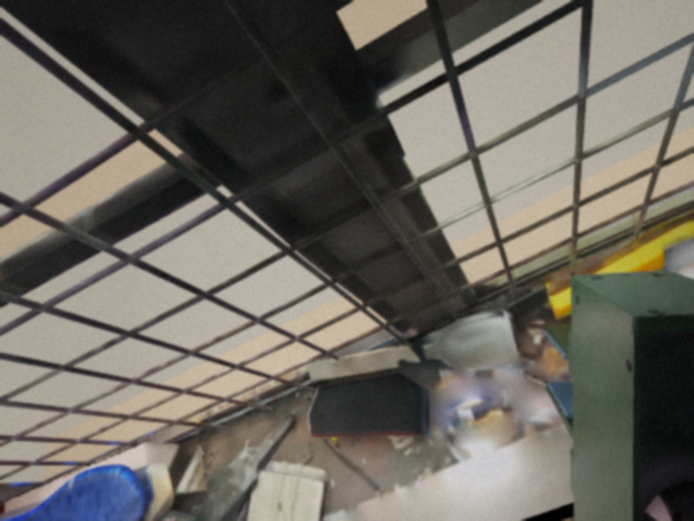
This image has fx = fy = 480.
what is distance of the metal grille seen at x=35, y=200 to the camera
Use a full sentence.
The camera is separated from the metal grille seen at x=35, y=200 by 0.169 m.

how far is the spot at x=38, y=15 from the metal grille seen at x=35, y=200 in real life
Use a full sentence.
The metal grille seen at x=35, y=200 and the spot at x=38, y=15 are 0.070 m apart.

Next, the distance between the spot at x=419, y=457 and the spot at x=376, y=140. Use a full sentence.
The segment joining the spot at x=419, y=457 and the spot at x=376, y=140 has a length of 0.300 m.

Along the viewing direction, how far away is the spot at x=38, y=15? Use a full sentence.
The spot at x=38, y=15 sits 0.121 m from the camera.

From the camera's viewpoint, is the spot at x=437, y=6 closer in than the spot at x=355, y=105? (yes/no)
Yes

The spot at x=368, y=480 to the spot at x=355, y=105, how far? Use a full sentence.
Measured in 3D, the distance from the spot at x=368, y=480 to the spot at x=355, y=105 is 0.338 m.

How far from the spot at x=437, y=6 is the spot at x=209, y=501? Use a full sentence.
The distance of the spot at x=209, y=501 from the spot at x=437, y=6 is about 0.449 m.

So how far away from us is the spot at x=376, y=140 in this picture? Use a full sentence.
From the viewpoint of this photo, the spot at x=376, y=140 is 0.197 m away.

